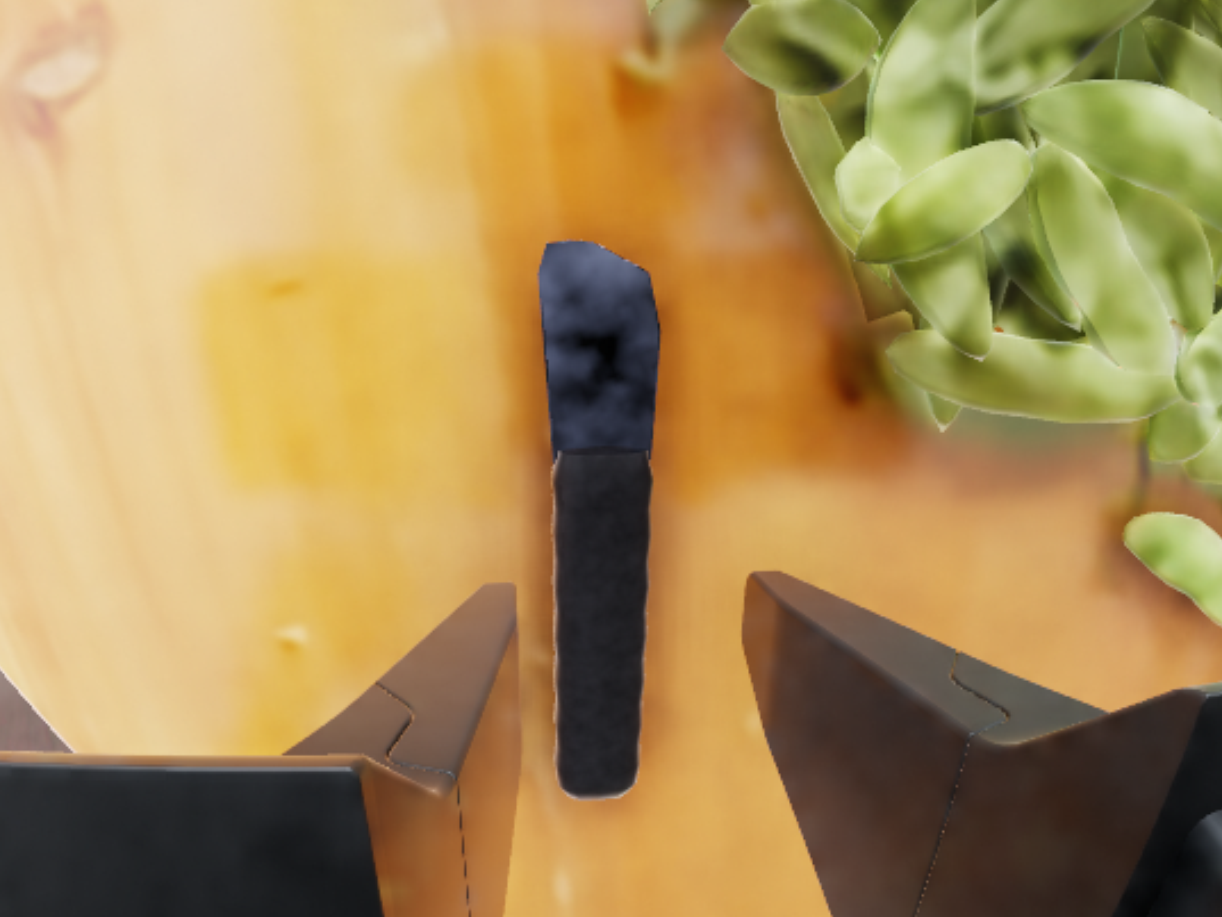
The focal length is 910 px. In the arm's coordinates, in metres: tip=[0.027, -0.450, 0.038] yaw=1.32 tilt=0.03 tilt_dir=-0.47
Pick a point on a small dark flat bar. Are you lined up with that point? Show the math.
Small dark flat bar: pixel (604, 340)
Where the gripper would land: (619, 570)
Gap right in the image ≈ -0.002 m
Gap up in the image ≈ 0.032 m
Image right, in the arm's axes = (cos(yaw), sin(yaw)) = (cos(1.32), sin(1.32)) = (0.248, 0.969)
Image up, in the arm's axes = (-sin(yaw), cos(yaw)) = (-0.969, 0.248)
Move = gap right × image right + gap up × image up = -0.002 × (0.248, 0.969) + 0.032 × (-0.969, 0.248) = (-0.032, 0.006) m
Target = tip + move = (0.027, -0.450) + (-0.032, 0.006) = (-0.005, -0.444) m
Length of the move = √((-0.032)² + 0.006²) = 0.033 m
Lined up (within 0.02 m)? 0.033 ≥ 0.02, so no
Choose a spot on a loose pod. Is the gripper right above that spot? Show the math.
Loose pod: pixel (1184, 560)
Where the gripper would land: (619, 570)
Gap right in the image ≈ 0.102 m
Gap up in the image ≈ -0.004 m
Image right, in the arm's axes = (cos(yaw), sin(yaw)) = (cos(1.32), sin(1.32)) = (0.248, 0.969)
Image up, in the arm's axes = (-sin(yaw), cos(yaw)) = (-0.969, 0.248)
Move = gap right × image right + gap up × image up = 0.102 × (0.248, 0.969) + (-0.004) × (-0.969, 0.248) = (0.029, 0.098) m
Target = tip + move = (0.027, -0.450) + (0.029, 0.098) = (0.056, -0.352) m
Length of the move = √(0.029² + 0.098²) = 0.102 m
Lined up (within 0.02 m)? 0.102 ≥ 0.02, so no
